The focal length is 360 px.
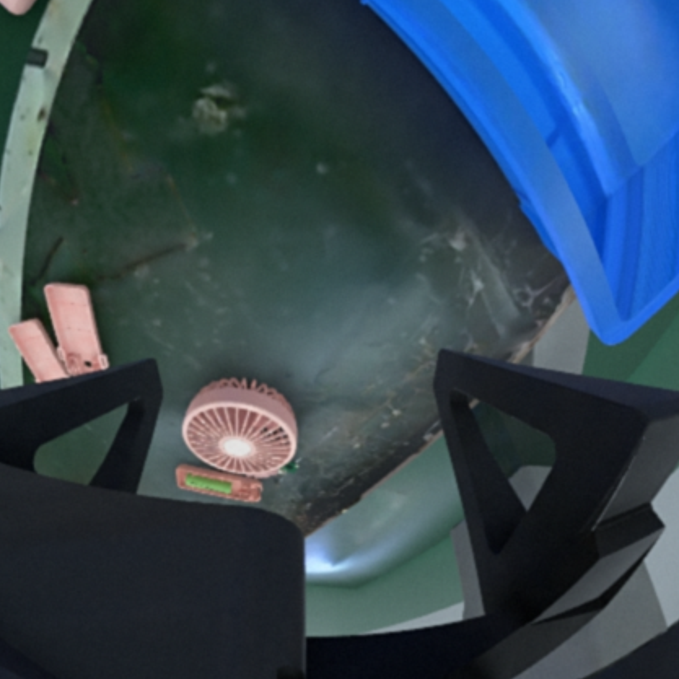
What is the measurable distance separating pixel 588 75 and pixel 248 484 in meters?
0.464

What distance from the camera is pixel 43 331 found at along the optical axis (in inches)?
9.24

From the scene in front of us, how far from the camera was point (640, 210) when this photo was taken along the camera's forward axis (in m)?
0.175

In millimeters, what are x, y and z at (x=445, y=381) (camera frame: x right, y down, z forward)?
(32, 13, 106)

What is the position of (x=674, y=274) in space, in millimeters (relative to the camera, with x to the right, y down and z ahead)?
(190, -33, 141)

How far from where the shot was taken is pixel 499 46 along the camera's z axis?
14.6 centimetres

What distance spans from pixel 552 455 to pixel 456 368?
447 mm

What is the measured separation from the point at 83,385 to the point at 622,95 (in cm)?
32.0

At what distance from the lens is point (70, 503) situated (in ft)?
0.088

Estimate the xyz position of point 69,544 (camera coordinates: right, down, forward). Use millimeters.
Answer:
(-25, 20, 24)

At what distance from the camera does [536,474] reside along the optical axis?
353mm

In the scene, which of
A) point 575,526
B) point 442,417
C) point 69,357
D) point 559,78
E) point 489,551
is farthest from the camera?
point 69,357

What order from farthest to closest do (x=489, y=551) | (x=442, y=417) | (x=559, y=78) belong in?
1. (x=559, y=78)
2. (x=442, y=417)
3. (x=489, y=551)

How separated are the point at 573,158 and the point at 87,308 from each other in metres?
0.366

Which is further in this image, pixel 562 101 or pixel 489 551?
pixel 562 101

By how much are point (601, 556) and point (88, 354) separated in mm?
335

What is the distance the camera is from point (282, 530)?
1.17 inches

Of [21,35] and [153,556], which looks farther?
[21,35]

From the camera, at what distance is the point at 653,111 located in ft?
0.520

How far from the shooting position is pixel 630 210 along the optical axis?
0.594 feet

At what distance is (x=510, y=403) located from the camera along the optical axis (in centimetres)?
7.1
